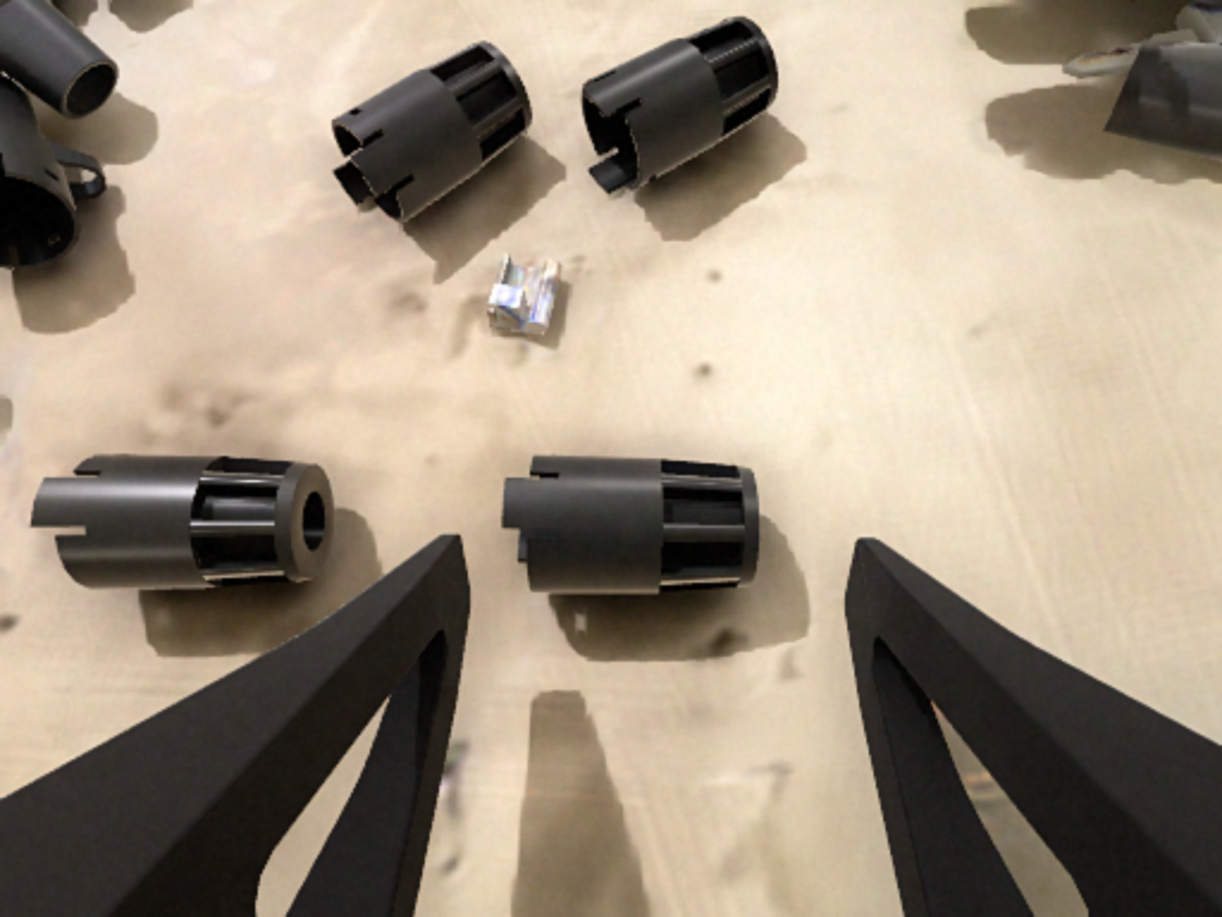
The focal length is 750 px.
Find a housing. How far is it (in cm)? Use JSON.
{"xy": [395, 144], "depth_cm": 15.5}
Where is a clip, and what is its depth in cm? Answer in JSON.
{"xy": [528, 311], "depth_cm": 16.3}
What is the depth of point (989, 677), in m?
0.071
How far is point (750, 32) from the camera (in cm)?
16.3
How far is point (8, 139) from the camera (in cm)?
15.8
